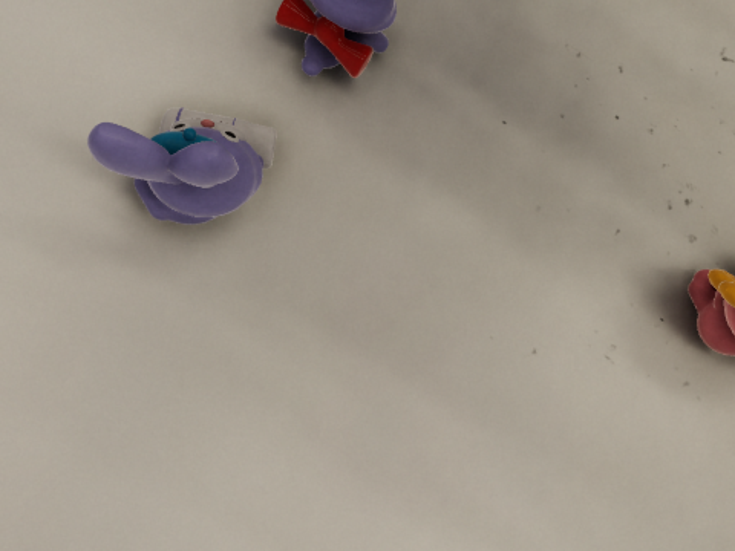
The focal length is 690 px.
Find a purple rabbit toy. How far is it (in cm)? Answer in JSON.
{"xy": [210, 181], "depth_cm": 20.2}
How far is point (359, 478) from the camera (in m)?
0.255
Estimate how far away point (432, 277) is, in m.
0.281
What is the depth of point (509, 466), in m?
0.271
